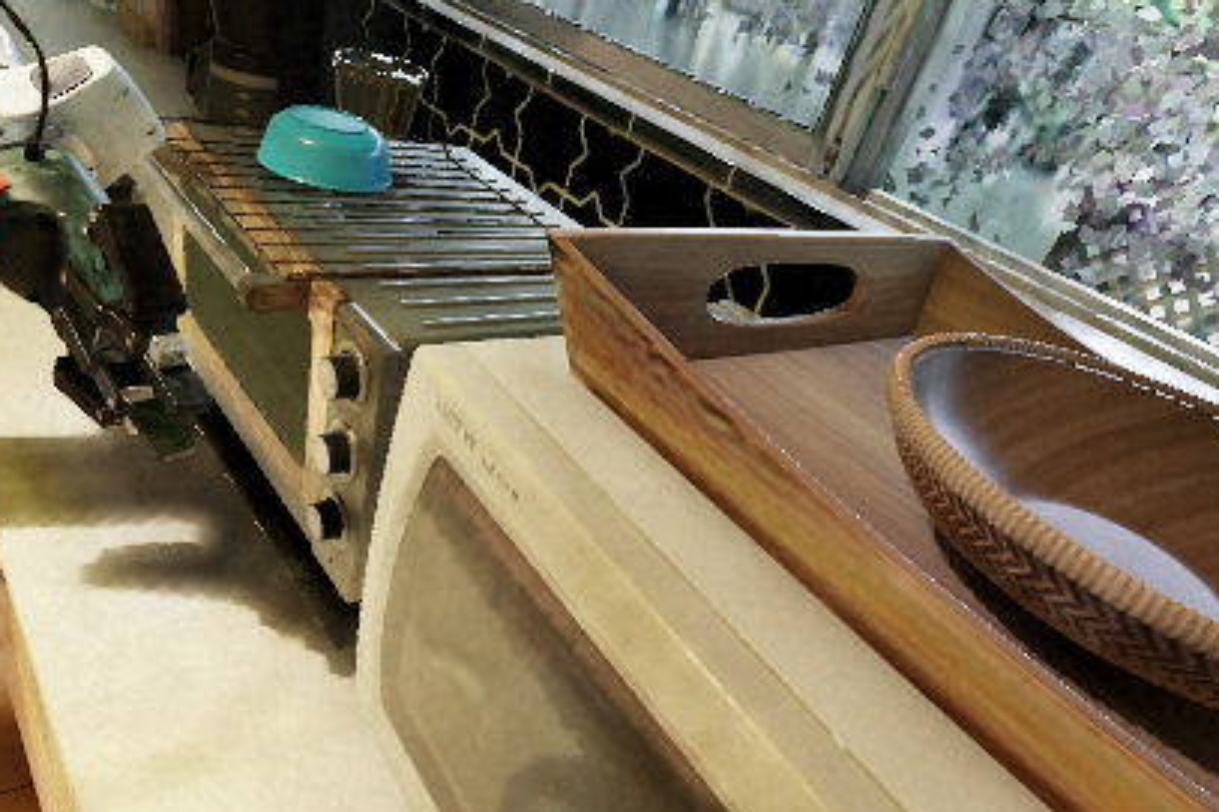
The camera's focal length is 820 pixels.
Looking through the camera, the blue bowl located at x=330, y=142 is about 674 millimetres away.
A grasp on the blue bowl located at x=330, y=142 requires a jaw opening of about 101 millimetres.
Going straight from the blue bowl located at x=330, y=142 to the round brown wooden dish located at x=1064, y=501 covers 590 millimetres.
